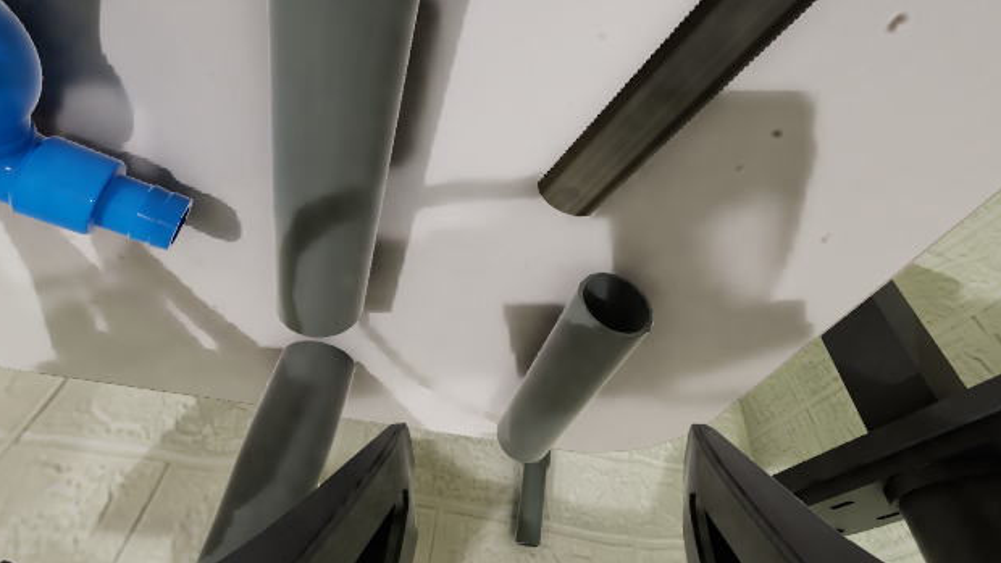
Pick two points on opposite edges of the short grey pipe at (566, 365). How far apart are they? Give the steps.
True span ≈ 2.5 cm
Edge pixels: (542, 346), (597, 391)
Span in the image = √((597 − 542)² + (391 − 346)²) = 71 px
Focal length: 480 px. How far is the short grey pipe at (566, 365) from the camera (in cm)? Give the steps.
Distance from the camera = focal length × true span ÷ span in the image = 480 × 2.5 ÷ 71 = 16.9 cm
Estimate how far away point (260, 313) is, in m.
0.18
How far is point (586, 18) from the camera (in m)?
0.10
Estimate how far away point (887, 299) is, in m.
0.31
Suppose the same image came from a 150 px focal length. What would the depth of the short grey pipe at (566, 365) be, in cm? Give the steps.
Distance from the camera = focal length × true span ÷ span in the image = 150 × 2.5 ÷ 71 = 5.3 cm
